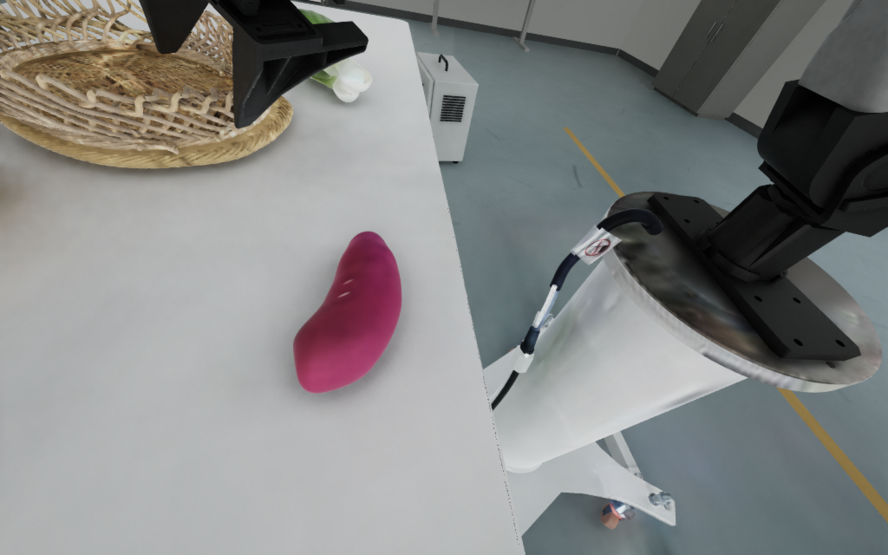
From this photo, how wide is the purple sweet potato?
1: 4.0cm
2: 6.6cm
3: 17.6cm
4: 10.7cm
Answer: 1
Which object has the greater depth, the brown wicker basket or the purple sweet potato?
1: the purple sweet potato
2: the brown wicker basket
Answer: 2
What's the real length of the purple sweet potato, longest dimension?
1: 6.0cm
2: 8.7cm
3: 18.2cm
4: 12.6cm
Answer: 2
